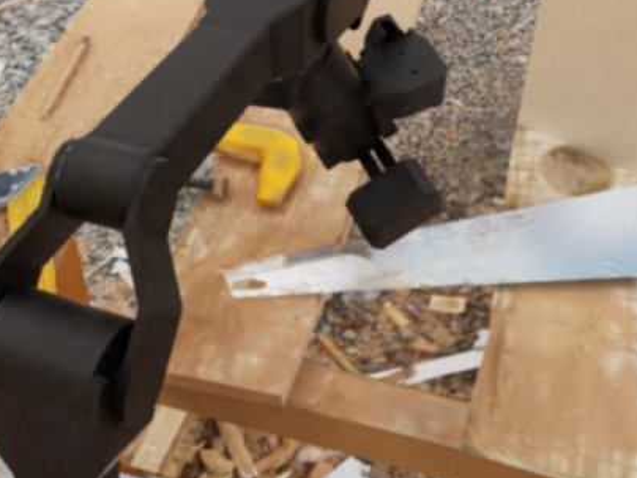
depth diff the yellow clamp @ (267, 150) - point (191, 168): 52.8 centimetres
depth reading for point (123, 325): 39.8 centimetres
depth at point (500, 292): 85.3 centimetres
